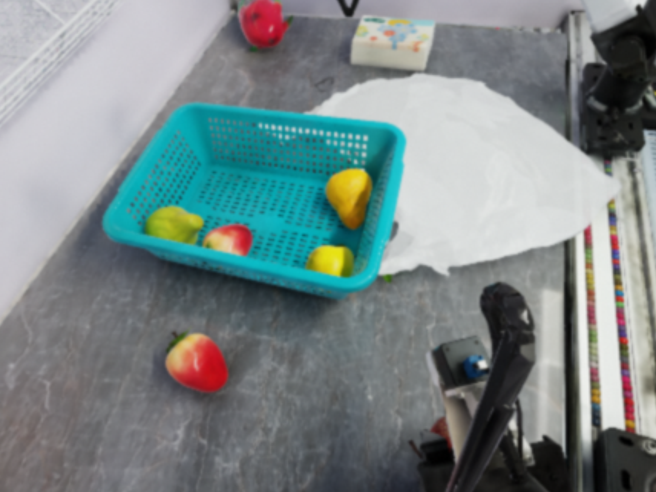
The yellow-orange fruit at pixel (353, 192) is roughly 0.059 metres across.
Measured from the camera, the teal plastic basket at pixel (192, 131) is 0.689 metres away.
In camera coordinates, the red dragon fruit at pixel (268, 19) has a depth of 0.866 metres.
